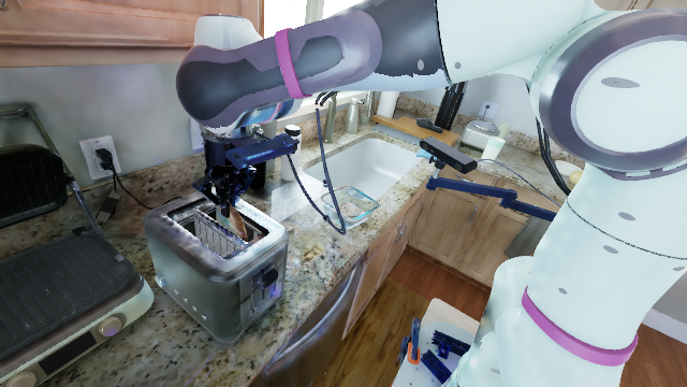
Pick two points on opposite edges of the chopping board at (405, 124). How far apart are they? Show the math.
Physical span ≈ 55.7 cm
Opposite edges: (375, 115), (456, 141)
Span in the image = √((456 - 375)² + (141 - 115)²) = 85 px
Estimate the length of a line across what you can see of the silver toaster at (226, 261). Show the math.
Physical span ≈ 31.5 cm
Opposite edges: (166, 203), (272, 305)
Span in the image = √((272 - 166)² + (305 - 203)²) = 147 px
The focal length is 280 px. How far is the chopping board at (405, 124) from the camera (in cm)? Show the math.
Distance from the camera = focal length · physical span / span in the image = 280 · 55.7 / 85 = 183.5 cm
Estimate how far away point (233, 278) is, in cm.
48.9
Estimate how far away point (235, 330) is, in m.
0.567
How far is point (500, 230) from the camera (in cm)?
177.5
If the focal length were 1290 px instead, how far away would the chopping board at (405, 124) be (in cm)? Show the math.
Distance from the camera = focal length · physical span / span in the image = 1290 · 55.7 / 85 = 845.3 cm
